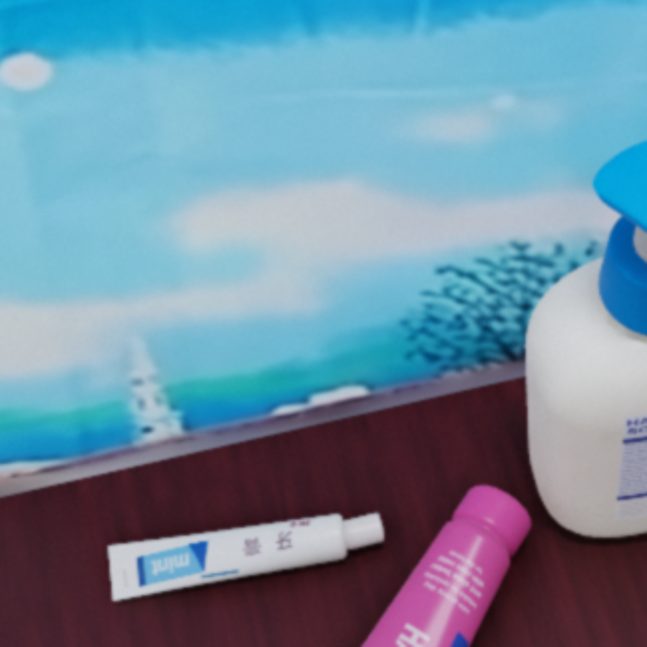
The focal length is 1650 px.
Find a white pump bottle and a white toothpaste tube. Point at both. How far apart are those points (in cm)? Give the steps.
White pump bottle: pixel (616, 446), depth ≈ 59.4 cm
White toothpaste tube: pixel (279, 538), depth ≈ 64.2 cm
Offset in the image plane ≈ 13.4 cm
Depth offset = 64.2 - 59.4 = 4.8 cm
Total distance = √(offset in the image plane² + depth offset²) = √(13.4² + 4.8²) = 14.2 cm
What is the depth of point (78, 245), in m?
0.596
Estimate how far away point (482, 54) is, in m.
0.573
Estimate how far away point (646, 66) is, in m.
0.599
